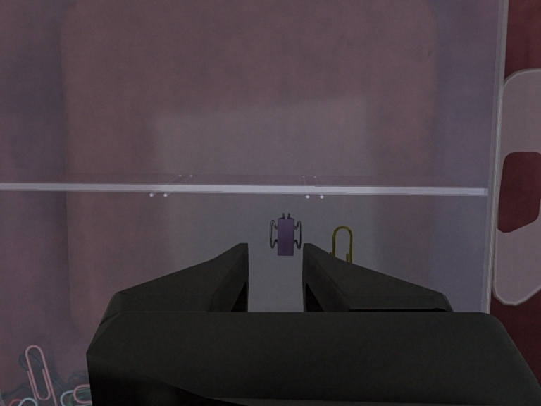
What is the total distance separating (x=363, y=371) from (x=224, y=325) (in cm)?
2.4

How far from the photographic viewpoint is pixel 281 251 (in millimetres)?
194

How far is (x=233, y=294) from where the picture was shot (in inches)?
5.05

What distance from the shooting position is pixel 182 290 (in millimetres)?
102

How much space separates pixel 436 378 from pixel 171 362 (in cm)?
4.1

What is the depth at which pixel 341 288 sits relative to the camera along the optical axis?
0.104 meters

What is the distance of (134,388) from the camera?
0.086 m

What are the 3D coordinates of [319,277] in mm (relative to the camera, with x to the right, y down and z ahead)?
(12, 18, 130)

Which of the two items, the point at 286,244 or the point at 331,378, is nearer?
the point at 331,378

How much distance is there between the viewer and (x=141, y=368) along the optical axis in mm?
85

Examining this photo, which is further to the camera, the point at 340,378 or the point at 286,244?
the point at 286,244

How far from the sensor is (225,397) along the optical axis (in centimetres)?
8.2

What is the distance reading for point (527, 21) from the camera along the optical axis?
194mm

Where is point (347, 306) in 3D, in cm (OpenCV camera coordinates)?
(1.4, 1.8, 9.6)

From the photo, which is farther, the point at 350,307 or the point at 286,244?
the point at 286,244

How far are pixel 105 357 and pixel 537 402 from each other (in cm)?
6.4

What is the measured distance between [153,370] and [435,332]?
46 millimetres

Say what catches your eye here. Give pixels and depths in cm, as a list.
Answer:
- purple binder clip [288,232]: 19.3 cm
